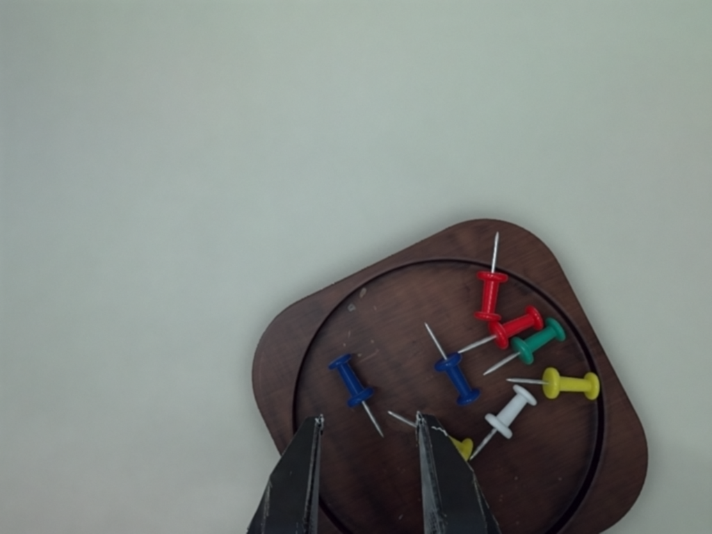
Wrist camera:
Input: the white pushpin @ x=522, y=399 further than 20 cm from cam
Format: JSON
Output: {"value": false}
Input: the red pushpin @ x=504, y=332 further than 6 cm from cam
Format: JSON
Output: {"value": true}
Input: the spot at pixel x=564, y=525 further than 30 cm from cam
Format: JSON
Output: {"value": false}
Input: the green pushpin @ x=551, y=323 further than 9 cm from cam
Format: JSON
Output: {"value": true}
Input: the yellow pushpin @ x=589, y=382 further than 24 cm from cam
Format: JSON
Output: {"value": false}
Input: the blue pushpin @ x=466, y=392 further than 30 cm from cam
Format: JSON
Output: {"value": false}
